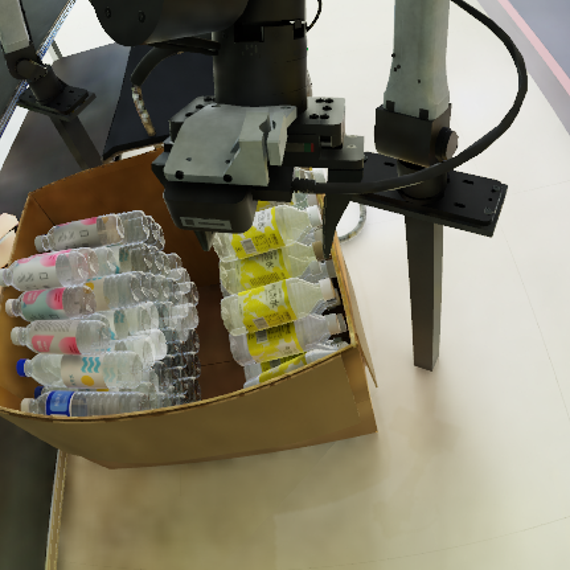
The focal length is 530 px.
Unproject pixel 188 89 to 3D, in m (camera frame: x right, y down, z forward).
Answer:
(-0.217, -0.425, 1.102)

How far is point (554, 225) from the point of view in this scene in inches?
47.49

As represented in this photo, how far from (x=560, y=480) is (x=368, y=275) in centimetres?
64.4

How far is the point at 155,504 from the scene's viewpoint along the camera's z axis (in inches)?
42.13

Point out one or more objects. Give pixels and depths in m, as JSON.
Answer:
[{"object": "peach soda bottle", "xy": [74, 306], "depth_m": 0.828}, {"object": "water bottle", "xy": [105, 376], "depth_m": 0.813}, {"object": "lemon soda bottle", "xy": [302, 302], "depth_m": 0.774}]

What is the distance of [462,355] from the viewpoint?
110.4 cm

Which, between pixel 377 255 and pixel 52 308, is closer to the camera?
pixel 52 308

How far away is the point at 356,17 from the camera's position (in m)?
1.892

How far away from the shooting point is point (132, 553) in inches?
40.01

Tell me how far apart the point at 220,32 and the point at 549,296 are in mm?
1074

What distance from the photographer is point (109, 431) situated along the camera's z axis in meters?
0.737

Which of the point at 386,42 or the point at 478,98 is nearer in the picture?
the point at 478,98

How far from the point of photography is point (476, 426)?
101.6cm

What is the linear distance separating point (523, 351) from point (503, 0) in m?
1.194

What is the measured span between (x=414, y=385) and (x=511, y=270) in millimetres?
359

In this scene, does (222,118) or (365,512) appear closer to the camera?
(222,118)

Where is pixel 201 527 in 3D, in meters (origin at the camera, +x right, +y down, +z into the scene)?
(-0.167, 0.508, 1.027)

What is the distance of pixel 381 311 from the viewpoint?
3.963ft
